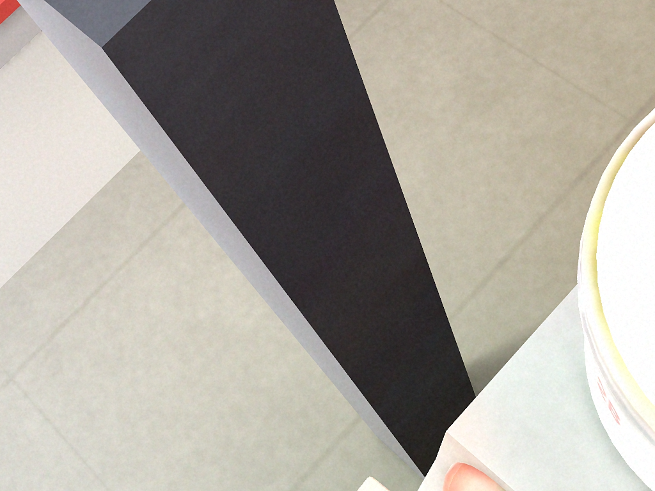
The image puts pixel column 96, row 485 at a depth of 6.1 ft.
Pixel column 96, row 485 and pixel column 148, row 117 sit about 4.6 ft from each other.
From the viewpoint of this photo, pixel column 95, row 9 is 1.7 ft away.
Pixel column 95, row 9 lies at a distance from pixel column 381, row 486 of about 1.1 ft.
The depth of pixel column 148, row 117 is 2.0 ft.
